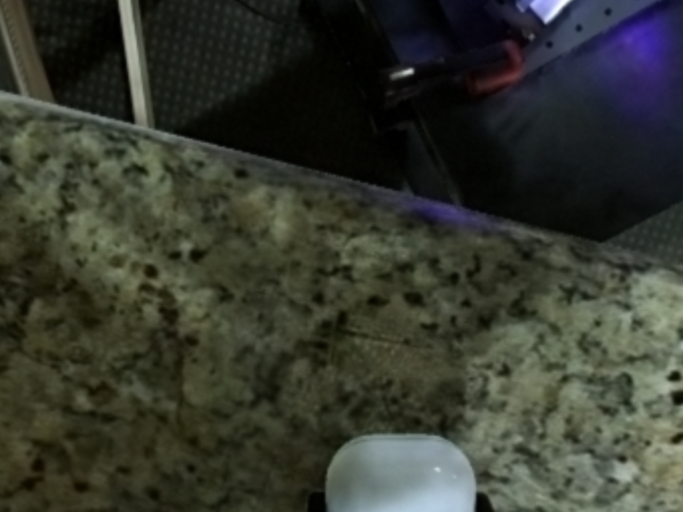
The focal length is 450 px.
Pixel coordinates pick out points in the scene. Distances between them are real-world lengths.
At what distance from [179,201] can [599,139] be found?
14.14 inches

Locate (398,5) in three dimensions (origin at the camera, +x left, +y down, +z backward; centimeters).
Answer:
(-4.7, -19.7, -37.5)

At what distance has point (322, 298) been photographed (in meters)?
0.163

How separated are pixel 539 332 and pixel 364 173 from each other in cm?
98.4

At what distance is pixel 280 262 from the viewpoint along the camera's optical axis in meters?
0.162

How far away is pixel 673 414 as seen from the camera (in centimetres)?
16.5

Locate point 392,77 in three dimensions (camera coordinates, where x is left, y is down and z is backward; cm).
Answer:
(-3.8, -12.6, -33.8)

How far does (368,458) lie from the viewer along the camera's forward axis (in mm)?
124

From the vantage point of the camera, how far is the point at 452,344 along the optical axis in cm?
16.4

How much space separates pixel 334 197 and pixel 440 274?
0.047m

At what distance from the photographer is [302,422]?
16.7cm

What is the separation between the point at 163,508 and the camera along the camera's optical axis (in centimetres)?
17.0

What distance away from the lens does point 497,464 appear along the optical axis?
0.167m

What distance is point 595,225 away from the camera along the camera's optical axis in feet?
1.269

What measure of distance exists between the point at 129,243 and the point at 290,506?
0.117 metres

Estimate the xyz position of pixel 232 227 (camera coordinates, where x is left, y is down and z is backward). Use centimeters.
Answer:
(3.9, -0.8, -16.2)
